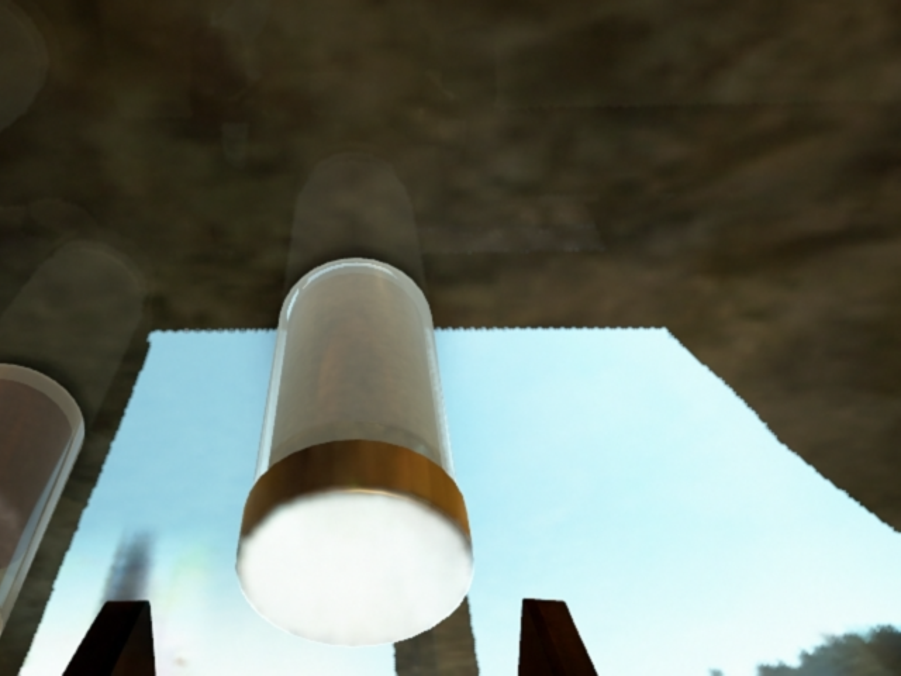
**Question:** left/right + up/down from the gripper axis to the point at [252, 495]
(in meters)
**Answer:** left 0.016 m, then up 0.021 m

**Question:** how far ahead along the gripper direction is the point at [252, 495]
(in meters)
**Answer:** 0.010 m

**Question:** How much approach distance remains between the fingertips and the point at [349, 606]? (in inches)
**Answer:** 0.3 in

